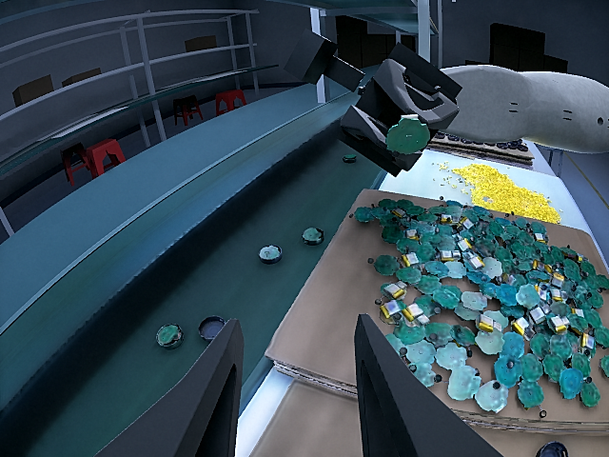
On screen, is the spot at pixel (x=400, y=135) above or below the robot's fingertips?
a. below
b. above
b. above
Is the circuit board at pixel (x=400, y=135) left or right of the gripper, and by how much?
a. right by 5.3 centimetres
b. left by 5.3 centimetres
a. right by 5.3 centimetres
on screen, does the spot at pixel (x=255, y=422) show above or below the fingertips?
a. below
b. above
a. below
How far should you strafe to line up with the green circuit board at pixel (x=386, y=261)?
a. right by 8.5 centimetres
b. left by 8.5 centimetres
a. right by 8.5 centimetres
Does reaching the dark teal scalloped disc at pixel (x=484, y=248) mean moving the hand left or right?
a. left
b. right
b. right
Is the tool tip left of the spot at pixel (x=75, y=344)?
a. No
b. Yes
a. No
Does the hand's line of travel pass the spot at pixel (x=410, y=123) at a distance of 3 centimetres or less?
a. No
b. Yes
a. No
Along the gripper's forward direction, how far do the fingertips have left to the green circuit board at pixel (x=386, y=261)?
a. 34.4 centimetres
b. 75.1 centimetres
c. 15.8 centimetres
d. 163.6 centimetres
c. 15.8 centimetres
